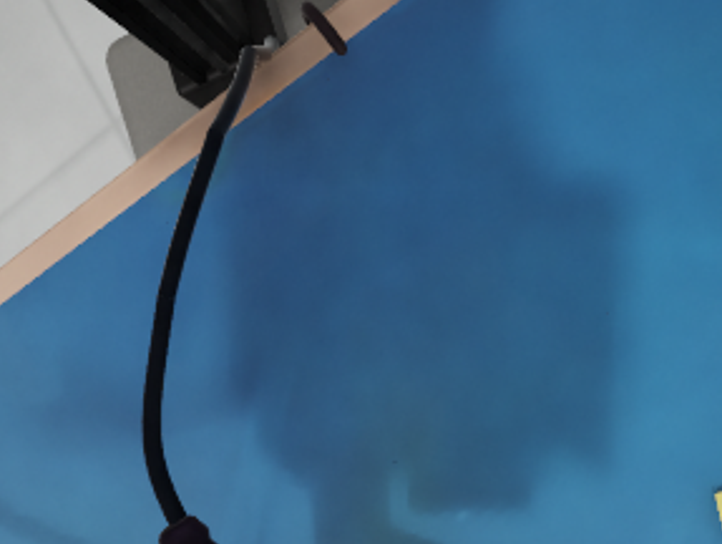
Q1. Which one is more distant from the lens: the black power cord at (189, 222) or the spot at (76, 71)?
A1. spot at (76, 71)

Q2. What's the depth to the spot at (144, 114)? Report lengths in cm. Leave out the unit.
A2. 80.4

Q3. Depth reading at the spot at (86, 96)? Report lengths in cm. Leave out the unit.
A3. 105.2

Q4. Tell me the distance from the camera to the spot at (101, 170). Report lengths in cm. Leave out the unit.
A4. 103.8

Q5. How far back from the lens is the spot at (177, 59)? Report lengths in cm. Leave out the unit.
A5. 62.1

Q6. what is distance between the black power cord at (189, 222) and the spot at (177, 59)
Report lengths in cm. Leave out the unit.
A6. 61.0

